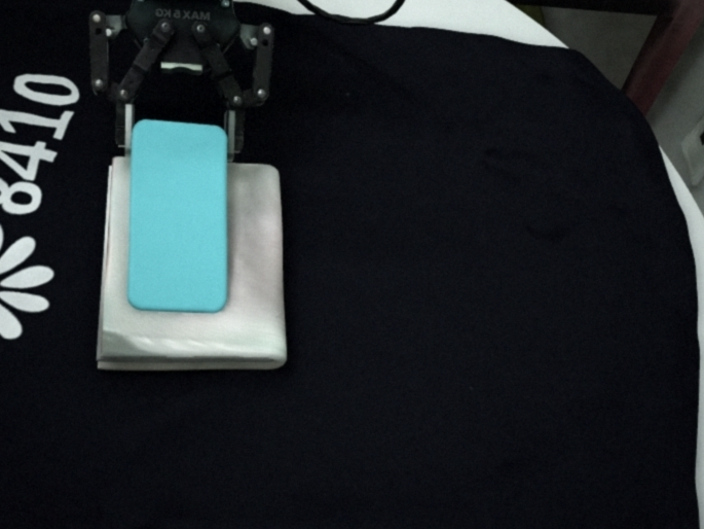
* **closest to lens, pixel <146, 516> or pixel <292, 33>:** pixel <146, 516>
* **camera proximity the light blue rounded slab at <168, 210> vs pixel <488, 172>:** the light blue rounded slab at <168, 210>
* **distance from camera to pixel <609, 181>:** 34 inches
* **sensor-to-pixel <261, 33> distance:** 28 inches
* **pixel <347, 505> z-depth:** 26 inches
